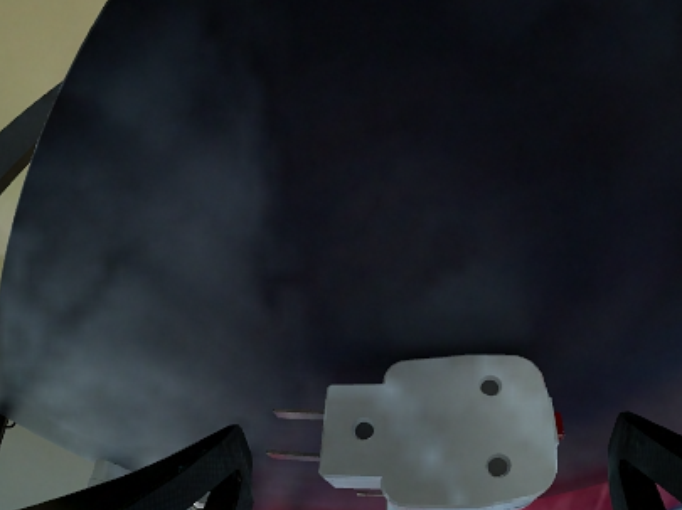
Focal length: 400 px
<question>Measure the sideways offset of the white electrical fitting seen at (465, 413) from the jaws. [centimetres]</question>
<answer>Right: 1.0 centimetres</answer>
<question>Does reaching the spot at (152, 340) mean moving the hand left or right?</question>
<answer>Left</answer>
<question>What's the remaining forward stroke to the white electrical fitting seen at (465, 413) (centimetres)?</question>
<answer>1.0 centimetres</answer>
<question>how far from the spot at (341, 295) are the gripper tips right now
[centimetres]</question>
<answer>4.3 centimetres</answer>
<question>Quick one: is the spot at (202, 337) leftward of the tool tip? Return a boolean.</question>
<answer>True</answer>
<question>tcp to the spot at (202, 337) along the approach axis, how far
[centimetres]</question>
<answer>2.2 centimetres</answer>
<question>After a 0.9 centimetres push forward along its pointing axis, is the end effector still shy of the spot at (152, 340)? Return a boolean.</question>
<answer>True</answer>
